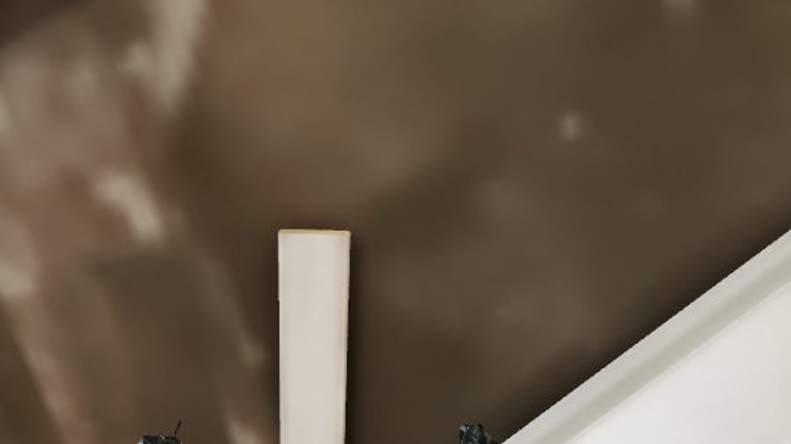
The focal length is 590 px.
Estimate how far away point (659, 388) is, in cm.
14.8
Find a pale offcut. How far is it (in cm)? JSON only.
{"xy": [305, 408], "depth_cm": 16.2}
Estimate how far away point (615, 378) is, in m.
0.158
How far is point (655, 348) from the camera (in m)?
0.156
